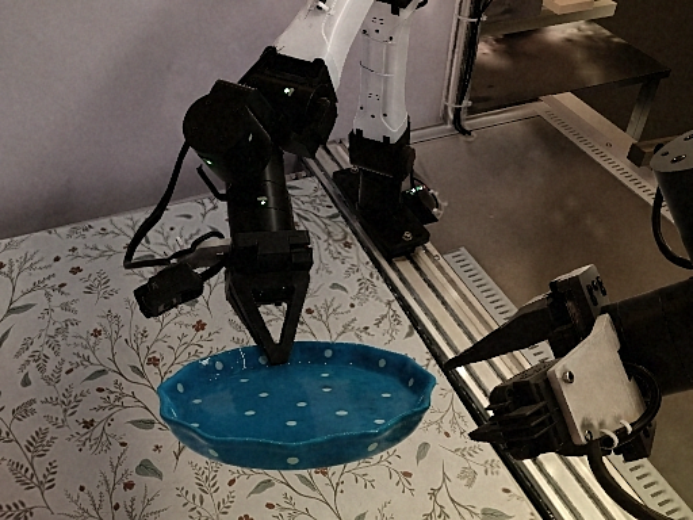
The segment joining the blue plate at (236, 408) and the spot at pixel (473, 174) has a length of 78.2 cm.
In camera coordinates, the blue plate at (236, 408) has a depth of 51.0 cm.
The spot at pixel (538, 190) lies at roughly 116.4 cm from the camera.
